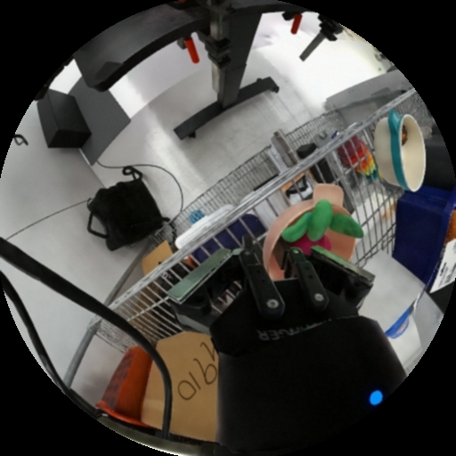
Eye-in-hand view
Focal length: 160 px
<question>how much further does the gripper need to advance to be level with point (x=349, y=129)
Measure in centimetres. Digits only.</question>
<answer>6.3</answer>
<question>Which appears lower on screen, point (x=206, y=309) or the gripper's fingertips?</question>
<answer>point (x=206, y=309)</answer>
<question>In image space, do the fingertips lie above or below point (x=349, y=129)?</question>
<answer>below</answer>
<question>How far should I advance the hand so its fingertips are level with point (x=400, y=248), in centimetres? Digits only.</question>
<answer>2.8</answer>
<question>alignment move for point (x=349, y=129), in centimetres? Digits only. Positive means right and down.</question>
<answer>+15.4, -15.9</answer>
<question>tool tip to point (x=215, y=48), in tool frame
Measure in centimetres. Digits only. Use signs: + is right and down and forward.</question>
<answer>-5.3, -25.1, +3.7</answer>
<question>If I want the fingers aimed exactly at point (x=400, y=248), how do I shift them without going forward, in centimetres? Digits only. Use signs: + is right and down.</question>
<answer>+34.4, +4.2</answer>
